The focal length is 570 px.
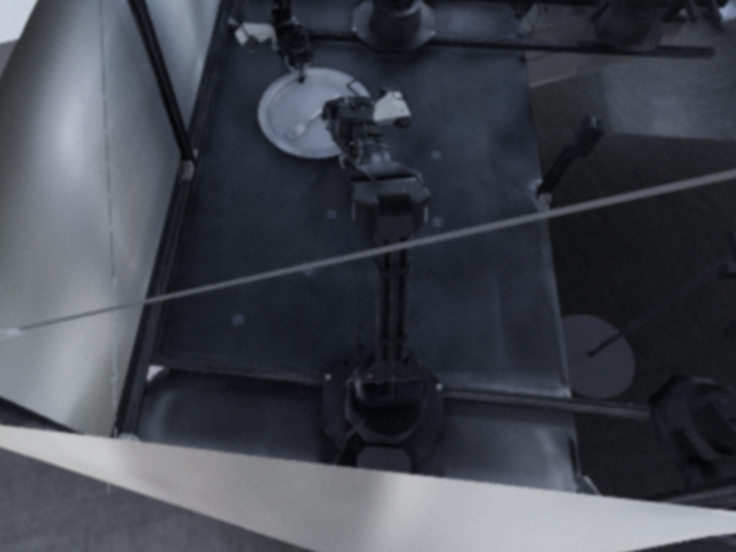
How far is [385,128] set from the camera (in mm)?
1285

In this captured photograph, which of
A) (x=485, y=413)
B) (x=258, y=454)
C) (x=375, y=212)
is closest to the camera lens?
(x=375, y=212)

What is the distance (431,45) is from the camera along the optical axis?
1.39 metres

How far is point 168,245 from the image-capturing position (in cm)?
110.1

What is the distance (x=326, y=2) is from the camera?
1439mm

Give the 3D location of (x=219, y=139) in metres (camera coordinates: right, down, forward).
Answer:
(-0.335, -0.305, 1.237)

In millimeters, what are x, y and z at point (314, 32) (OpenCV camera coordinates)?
(-133, -603, 1363)

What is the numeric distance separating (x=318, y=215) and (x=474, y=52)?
597mm

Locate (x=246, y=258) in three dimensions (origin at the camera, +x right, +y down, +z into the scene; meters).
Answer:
(-0.245, -0.034, 1.128)

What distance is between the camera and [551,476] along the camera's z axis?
102.4 cm

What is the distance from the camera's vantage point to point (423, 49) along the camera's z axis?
139.2cm

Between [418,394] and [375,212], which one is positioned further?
[418,394]

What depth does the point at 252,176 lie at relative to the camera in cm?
120.6

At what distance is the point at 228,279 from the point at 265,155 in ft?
0.99

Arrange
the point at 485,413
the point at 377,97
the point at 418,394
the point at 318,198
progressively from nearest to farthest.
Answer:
the point at 418,394, the point at 485,413, the point at 318,198, the point at 377,97

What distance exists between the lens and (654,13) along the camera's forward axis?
1.37 m

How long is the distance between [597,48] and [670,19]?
17.9 centimetres

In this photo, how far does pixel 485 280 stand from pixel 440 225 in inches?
5.55

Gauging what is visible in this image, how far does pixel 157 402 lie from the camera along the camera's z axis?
1.00 meters

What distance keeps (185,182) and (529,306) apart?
28.66 inches

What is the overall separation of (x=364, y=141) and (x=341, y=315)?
359 millimetres

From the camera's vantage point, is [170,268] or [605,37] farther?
[605,37]

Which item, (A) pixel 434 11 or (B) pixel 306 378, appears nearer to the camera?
(B) pixel 306 378
